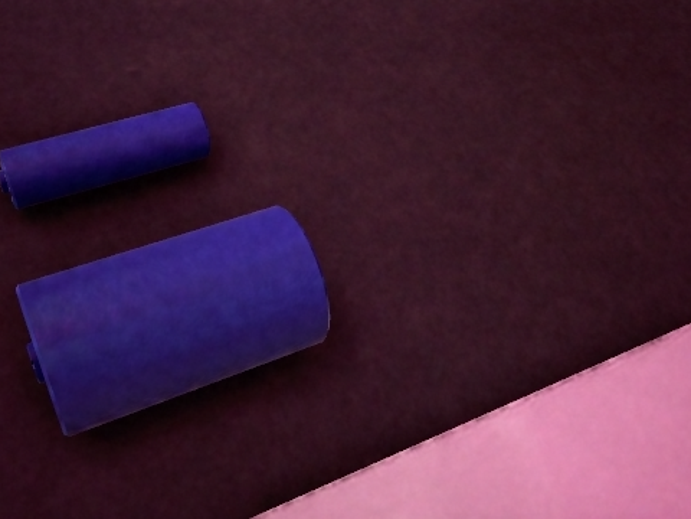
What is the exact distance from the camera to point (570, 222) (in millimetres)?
224

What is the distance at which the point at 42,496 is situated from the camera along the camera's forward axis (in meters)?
0.162

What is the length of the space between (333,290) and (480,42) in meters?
0.100

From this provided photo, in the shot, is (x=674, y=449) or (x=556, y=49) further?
(x=556, y=49)

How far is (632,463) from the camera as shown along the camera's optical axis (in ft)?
0.612

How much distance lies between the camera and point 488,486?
6.96 inches

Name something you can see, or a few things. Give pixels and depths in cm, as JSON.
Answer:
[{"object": "thin blue cylinder", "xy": [164, 129], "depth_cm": 19.3}, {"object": "large blue cylinder", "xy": [156, 351], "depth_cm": 15.2}]

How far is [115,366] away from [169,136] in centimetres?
6.7

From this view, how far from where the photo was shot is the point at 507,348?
0.201m

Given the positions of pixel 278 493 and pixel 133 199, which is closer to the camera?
pixel 278 493

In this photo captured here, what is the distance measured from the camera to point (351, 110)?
226mm

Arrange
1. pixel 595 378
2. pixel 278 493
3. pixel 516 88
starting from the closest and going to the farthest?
pixel 278 493 → pixel 595 378 → pixel 516 88

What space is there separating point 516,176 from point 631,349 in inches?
2.19

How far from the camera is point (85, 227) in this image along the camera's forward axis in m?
0.193

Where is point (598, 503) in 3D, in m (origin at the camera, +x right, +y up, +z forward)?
(0.056, -0.054, 0.180)

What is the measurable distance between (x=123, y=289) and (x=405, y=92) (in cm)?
11.4

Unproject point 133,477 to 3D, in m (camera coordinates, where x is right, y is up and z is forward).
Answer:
(-0.045, -0.046, 0.168)

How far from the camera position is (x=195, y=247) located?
0.161 metres
